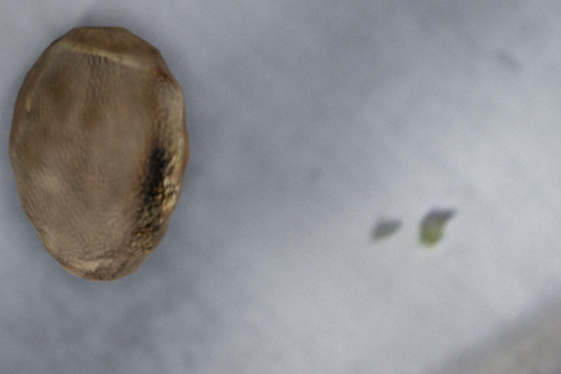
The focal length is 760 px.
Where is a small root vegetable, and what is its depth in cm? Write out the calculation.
Pixel: (96, 219)
Opposite edges: (99, 26), (99, 281)
Apparent size = 281 - 26 = 255 px
Real size: about 5.4 cm
Depth = focal length * real size / apparent size = 760 * 5.4 / 255 = 16.1 cm
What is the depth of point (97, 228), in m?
0.150
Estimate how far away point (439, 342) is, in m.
0.210
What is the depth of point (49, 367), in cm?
19.9
